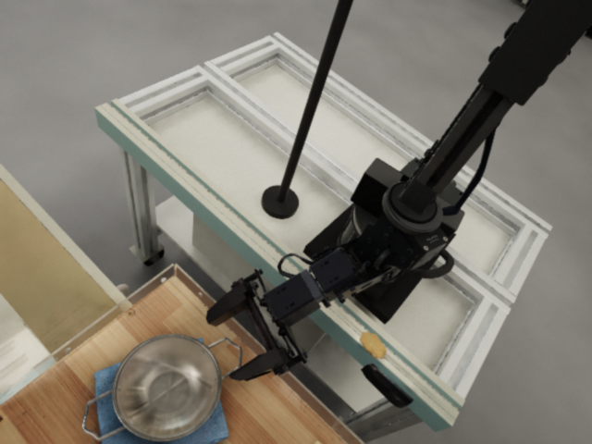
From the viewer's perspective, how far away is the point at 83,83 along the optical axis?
1.324 metres

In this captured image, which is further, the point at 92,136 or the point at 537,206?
the point at 537,206

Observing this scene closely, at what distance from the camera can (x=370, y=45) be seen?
1880 mm

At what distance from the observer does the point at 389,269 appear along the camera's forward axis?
0.369m

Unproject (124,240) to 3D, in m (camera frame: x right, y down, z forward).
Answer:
(-0.438, 0.048, 1.042)

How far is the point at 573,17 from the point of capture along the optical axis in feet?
0.609

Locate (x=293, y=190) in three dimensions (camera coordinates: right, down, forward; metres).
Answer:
(-0.004, -0.051, 0.658)

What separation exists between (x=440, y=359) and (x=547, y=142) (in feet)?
5.250

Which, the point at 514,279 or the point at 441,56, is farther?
the point at 441,56

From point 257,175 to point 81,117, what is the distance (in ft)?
2.830

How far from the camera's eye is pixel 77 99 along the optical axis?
4.195ft

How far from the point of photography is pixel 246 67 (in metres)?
0.789

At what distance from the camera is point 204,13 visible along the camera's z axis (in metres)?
1.718

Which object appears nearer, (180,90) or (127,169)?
(180,90)

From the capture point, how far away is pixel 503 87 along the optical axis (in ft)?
0.724

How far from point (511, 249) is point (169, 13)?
1598 mm

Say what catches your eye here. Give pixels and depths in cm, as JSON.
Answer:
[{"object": "silver metal pot", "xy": [178, 377], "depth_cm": 40.5}]

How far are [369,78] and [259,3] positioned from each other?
25.03 inches
